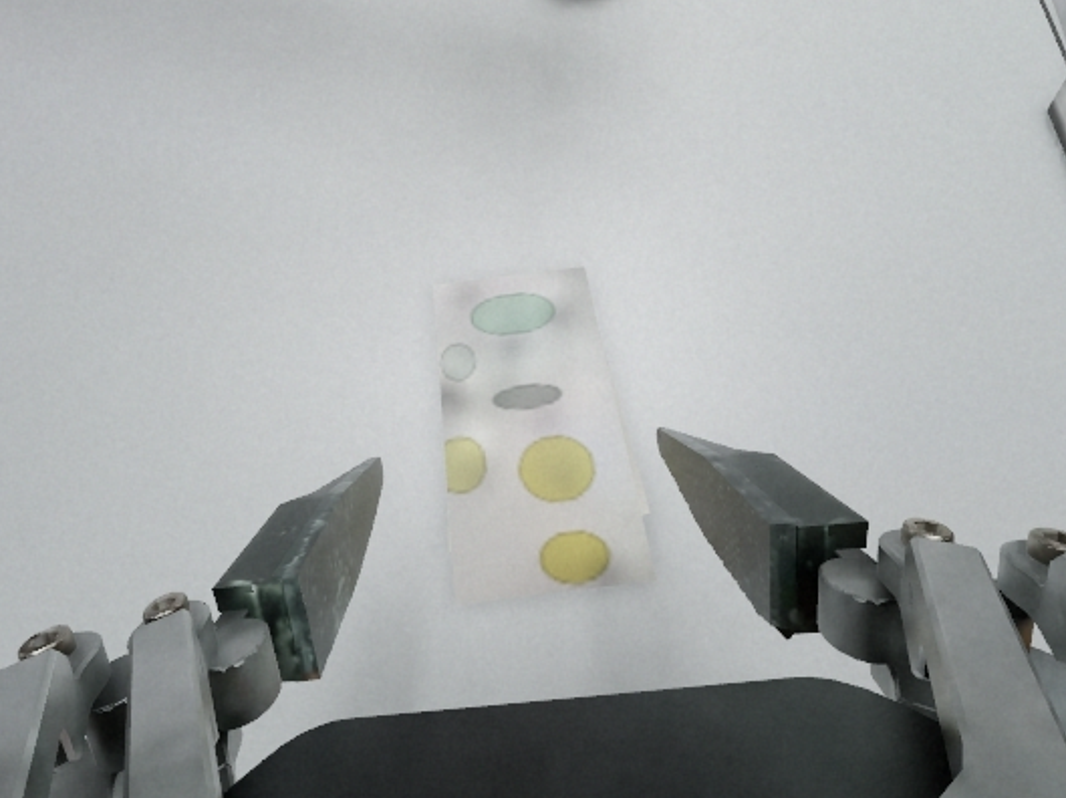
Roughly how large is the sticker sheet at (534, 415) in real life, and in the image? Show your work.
Physical size ≈ 13.2 cm
Endpoints: (517, 274), (556, 592)
Size in the image = √((556 - 517)² + (592 - 274)²) = 320 px
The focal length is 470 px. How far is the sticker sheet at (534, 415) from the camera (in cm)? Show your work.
Distance from the camera = focal length × physical size / size in the image = 470 × 13.2 / 320 = 19.4 cm
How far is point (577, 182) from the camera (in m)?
0.25
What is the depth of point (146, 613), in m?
0.06
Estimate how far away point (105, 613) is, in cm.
17.9
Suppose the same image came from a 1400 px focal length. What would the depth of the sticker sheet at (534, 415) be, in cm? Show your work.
Distance from the camera = focal length × physical size / size in the image = 1400 × 13.2 / 320 = 57.8 cm
